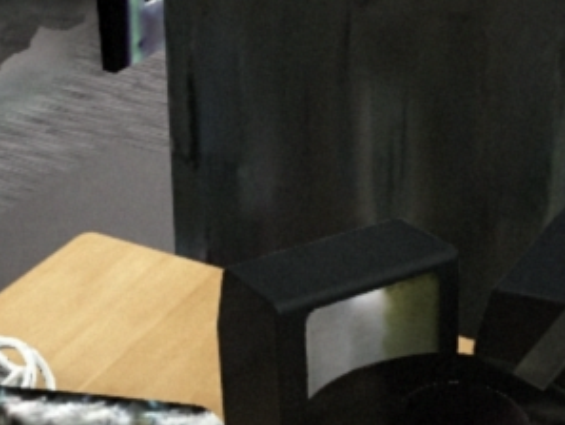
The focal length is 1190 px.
Now determine: the spot at pixel x=136, y=334 or the spot at pixel x=172, y=96, which is farther from the camera?
[a] the spot at pixel x=172, y=96 [b] the spot at pixel x=136, y=334
Answer: a
Based on this photo, what's the distance between the spot at pixel x=314, y=263 and the spot at pixel x=136, y=334?
[a] 277 mm [b] 652 mm [c] 425 mm
Answer: a
quick q: the spot at pixel x=449, y=410 farther from cam than the spot at pixel x=531, y=90?
[a] Yes [b] No
Answer: b
Which is the far one, the spot at pixel x=314, y=263 or the spot at pixel x=158, y=267?
[a] the spot at pixel x=314, y=263 [b] the spot at pixel x=158, y=267
Answer: b
The spot at pixel x=449, y=410 is how far from the spot at pixel x=158, y=267?
[a] 1967 mm [b] 967 mm [c] 475 mm
Answer: c
does the spot at pixel x=196, y=10 sit further than 500 mm away from the lens
[a] No [b] Yes
Answer: b
